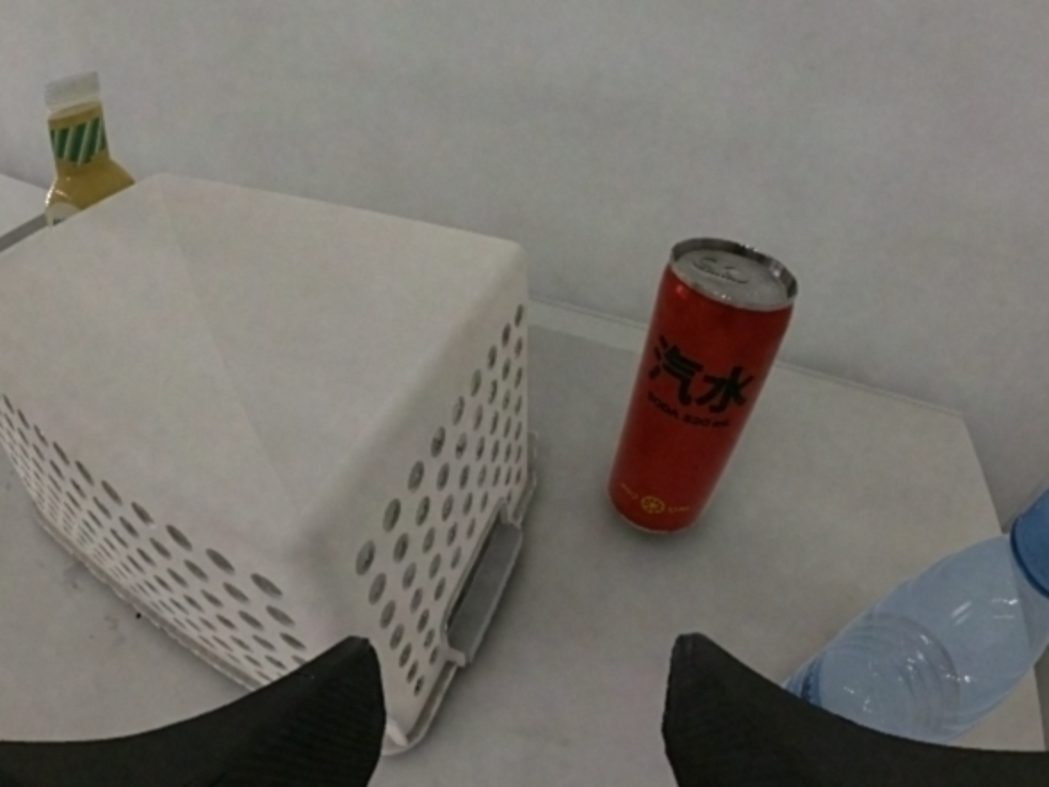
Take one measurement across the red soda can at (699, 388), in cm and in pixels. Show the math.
Real span ≈ 5.4 cm
Edge pixels: (637, 372), (756, 403)
Span in pixels = √((756 - 637)² + (403 - 372)²) = 123 px
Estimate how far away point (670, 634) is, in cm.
22.5
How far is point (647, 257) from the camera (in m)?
0.408
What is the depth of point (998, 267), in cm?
31.6
